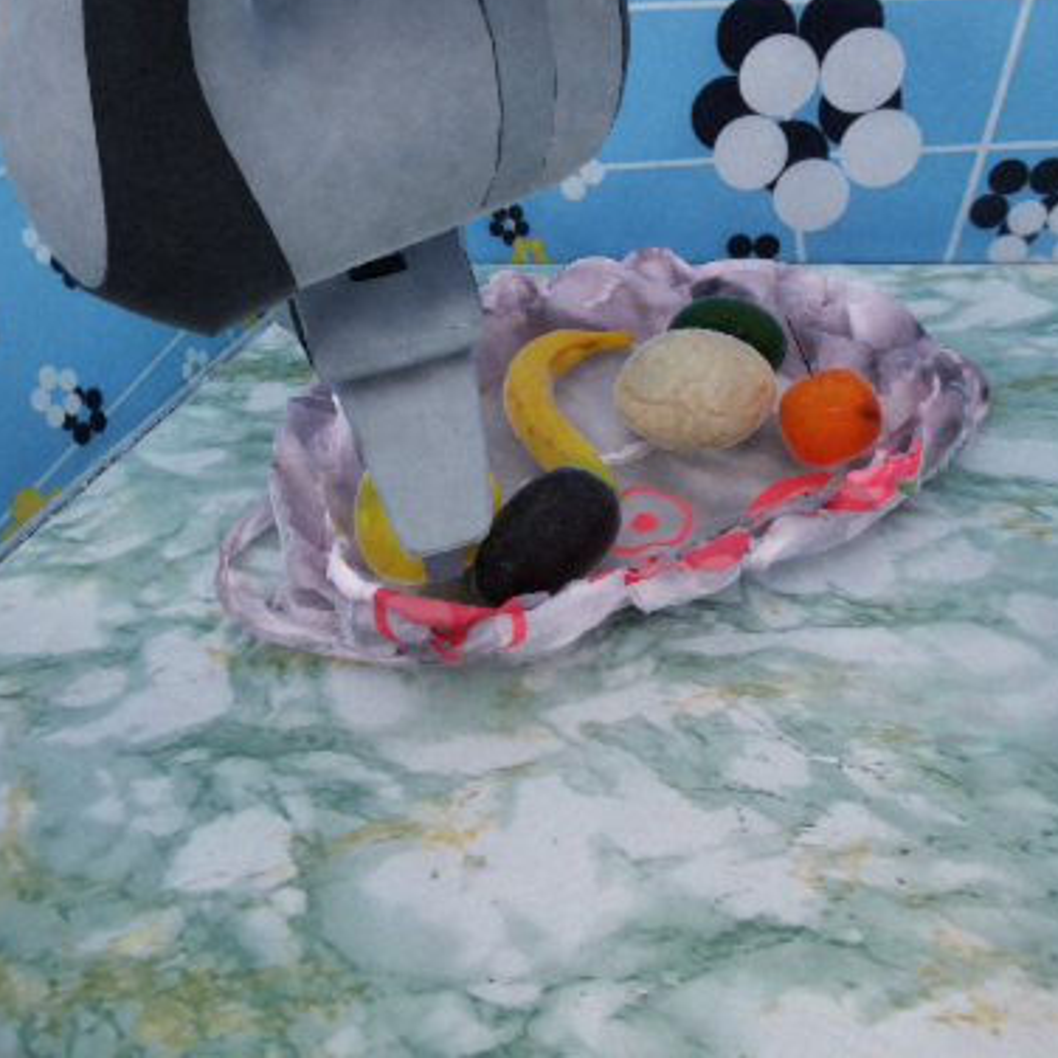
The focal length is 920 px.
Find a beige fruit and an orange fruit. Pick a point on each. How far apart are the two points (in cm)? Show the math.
Beige fruit: pixel (676, 389), depth ≈ 49.8 cm
Orange fruit: pixel (845, 426), depth ≈ 46.7 cm
Difference in the image plane ≈ 8.2 cm
Depth difference = 49.8 - 46.7 = 3.1 cm
Straight-line distance = √(difference in the image plane² + depth difference²) = √(8.2² + 3.1²) = 8.8 cm
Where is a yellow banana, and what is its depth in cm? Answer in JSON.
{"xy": [536, 392], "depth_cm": 55.3}
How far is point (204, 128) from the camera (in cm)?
19.7
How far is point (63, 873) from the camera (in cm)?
37.0
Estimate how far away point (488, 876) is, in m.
0.34
